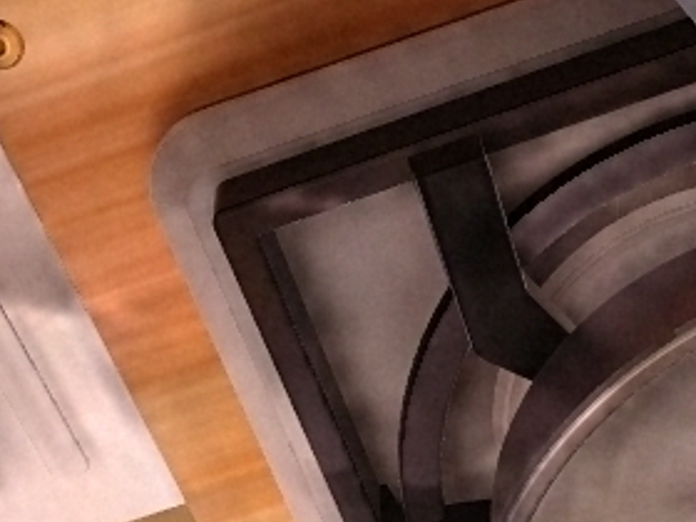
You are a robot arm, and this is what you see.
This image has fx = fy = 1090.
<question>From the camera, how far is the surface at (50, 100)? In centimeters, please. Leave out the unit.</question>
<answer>17.1</answer>
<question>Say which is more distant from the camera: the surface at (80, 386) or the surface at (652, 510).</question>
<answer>surface at (80, 386)</answer>
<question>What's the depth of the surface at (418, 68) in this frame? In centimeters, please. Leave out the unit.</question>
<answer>16.2</answer>
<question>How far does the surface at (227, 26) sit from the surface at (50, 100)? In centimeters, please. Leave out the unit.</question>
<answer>3.0</answer>
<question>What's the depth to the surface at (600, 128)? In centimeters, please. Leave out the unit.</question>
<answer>16.3</answer>
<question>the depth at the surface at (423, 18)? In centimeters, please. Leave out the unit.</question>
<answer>16.8</answer>
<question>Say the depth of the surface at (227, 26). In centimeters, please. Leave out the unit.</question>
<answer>16.7</answer>
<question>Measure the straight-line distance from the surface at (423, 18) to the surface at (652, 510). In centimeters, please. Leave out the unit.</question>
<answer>8.3</answer>
